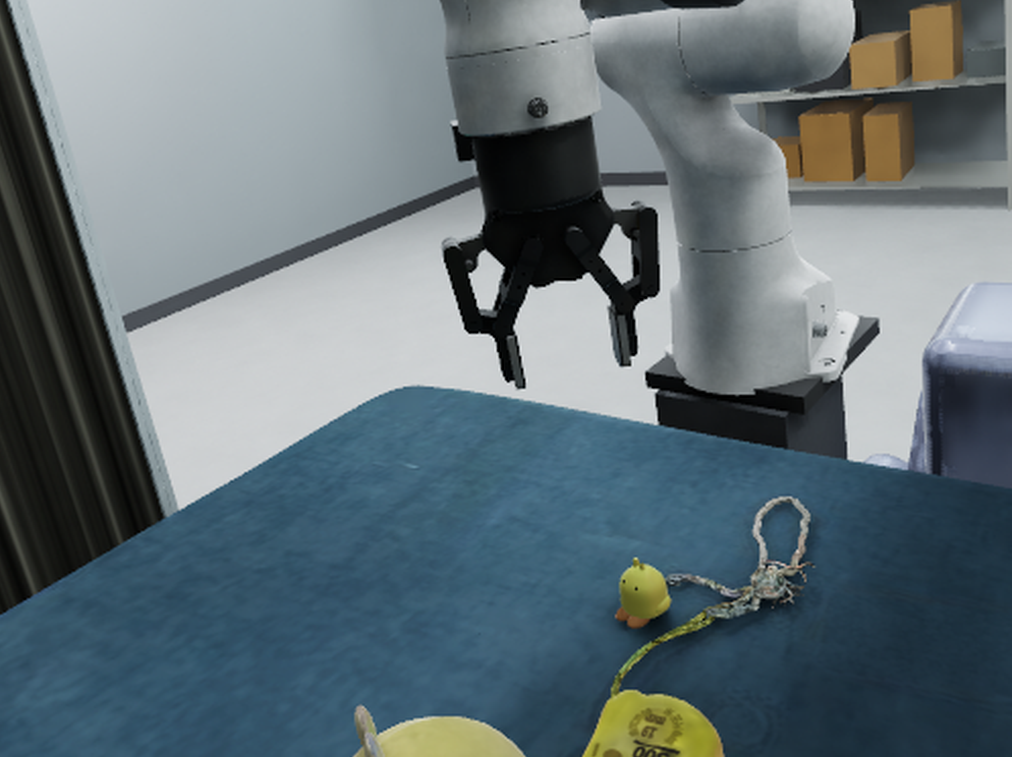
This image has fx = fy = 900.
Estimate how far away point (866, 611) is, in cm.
57.2
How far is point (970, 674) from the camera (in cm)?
51.1
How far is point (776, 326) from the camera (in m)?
0.851
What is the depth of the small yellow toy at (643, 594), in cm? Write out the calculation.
True size ≈ 3.9 cm
Endpoints: (627, 623), (657, 570)
Apparent size = √((657 - 627)² + (623 - 570)²) = 61 px
Depth = focal length × true size / apparent size = 900 × 3.9 / 61 = 57.5 cm
